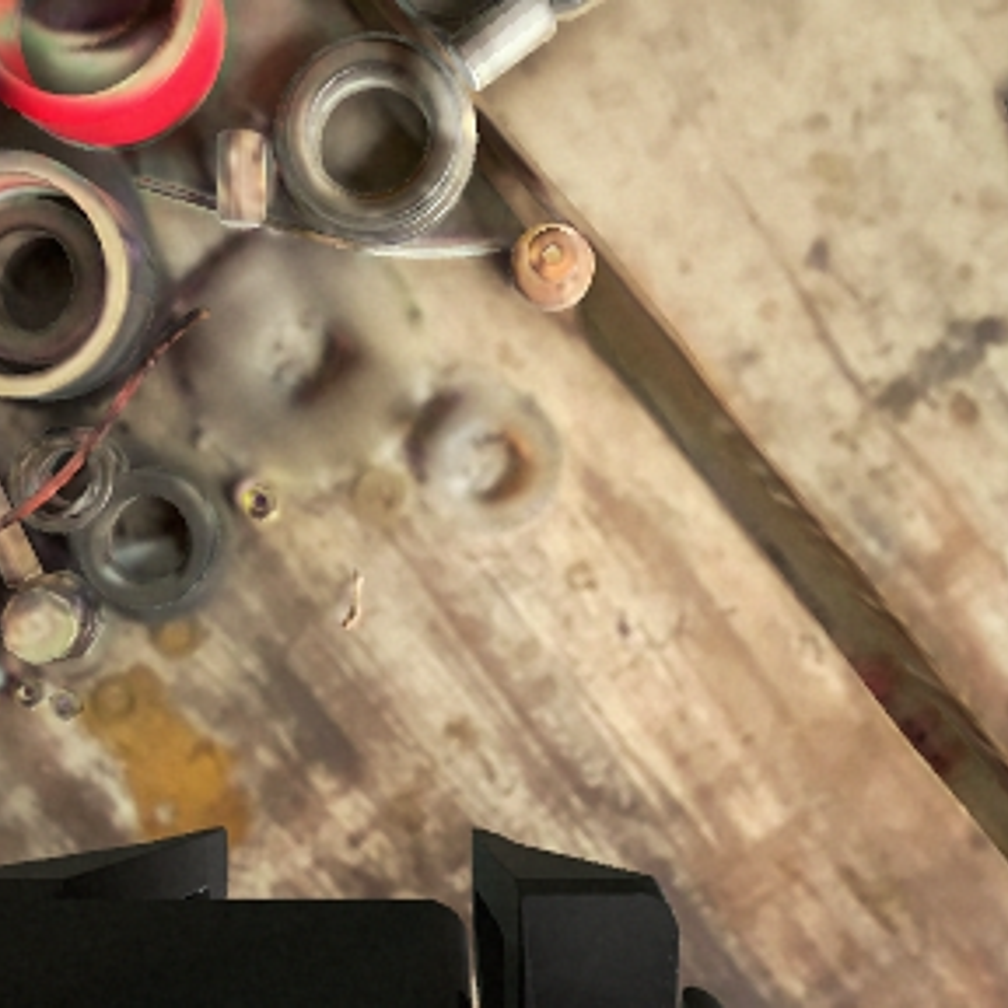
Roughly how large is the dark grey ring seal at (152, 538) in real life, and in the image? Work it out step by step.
True span: about 3.3 cm
Edges: (105, 598), (197, 483)
Span in pixels = sqrt((197 - 105)^2 + (598 - 483)^2) = 147 px
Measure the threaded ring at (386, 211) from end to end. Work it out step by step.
True span: about 4.1 cm
Edges: (374, 32), (374, 241)
Span in pixels = 241 - 32 = 209 px
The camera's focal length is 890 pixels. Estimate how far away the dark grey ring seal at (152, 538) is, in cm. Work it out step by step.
Depth = focal length * true span / span in pixels = 890 * 3.3 / 147 = 20.0 cm
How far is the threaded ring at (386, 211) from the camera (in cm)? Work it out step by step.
Depth = focal length * true span / span in pixels = 890 * 4.1 / 209 = 17.5 cm
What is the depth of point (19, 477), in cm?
19.5
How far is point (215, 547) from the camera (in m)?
0.200
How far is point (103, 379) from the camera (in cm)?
19.8
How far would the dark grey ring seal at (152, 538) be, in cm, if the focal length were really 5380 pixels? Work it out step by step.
Depth = focal length * true span / span in pixels = 5380 * 3.3 / 147 = 120.8 cm
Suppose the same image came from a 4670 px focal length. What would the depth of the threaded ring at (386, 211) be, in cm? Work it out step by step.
Depth = focal length * true span / span in pixels = 4670 * 4.1 / 209 = 91.6 cm
